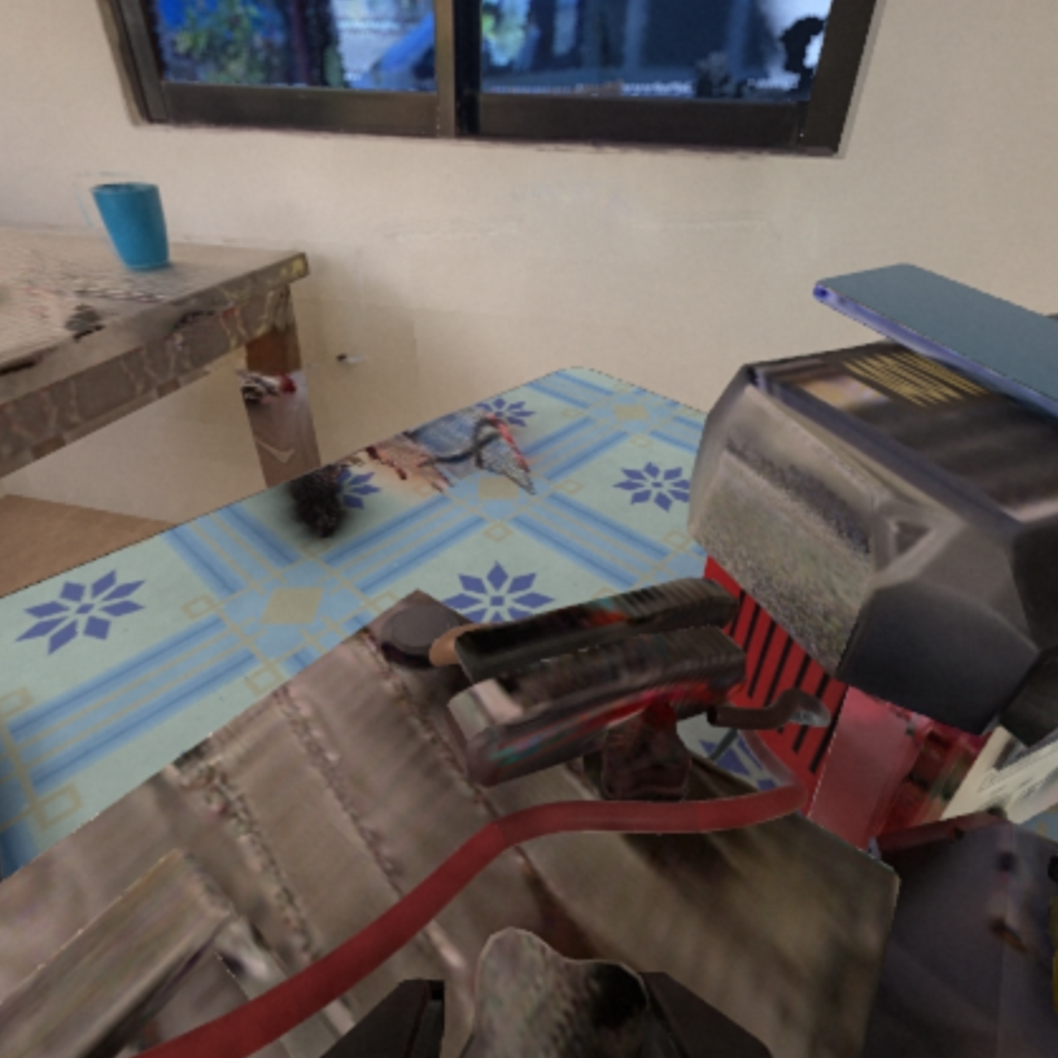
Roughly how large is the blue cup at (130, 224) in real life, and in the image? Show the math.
Actual size ≈ 13.9 cm
Endpoints: (122, 182), (139, 264)
Size in the image = √((139 - 122)² + (264 - 182)²) = 84 px
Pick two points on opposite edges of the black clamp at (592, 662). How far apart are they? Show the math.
Actual size ≈ 2.9 cm
Endpoints: (578, 603), (608, 729)
Size in the image = √((608 - 578)² + (729 - 603)²) = 130 px
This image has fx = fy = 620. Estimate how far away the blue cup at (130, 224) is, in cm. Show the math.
Distance = focal length · actual size / size in the image = 620 · 13.9 / 84 = 102.6 cm
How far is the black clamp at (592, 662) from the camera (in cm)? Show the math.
Distance = focal length · actual size / size in the image = 620 · 2.9 / 130 = 13.8 cm
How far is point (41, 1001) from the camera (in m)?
0.092
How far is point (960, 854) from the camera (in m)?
0.174
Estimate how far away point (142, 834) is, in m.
0.123
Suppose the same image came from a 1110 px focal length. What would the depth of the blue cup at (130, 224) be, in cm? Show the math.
Distance = focal length · actual size / size in the image = 1110 · 13.9 / 84 = 183.7 cm
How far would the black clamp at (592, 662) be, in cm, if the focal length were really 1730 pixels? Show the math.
Distance = focal length · actual size / size in the image = 1730 · 2.9 / 130 = 38.6 cm
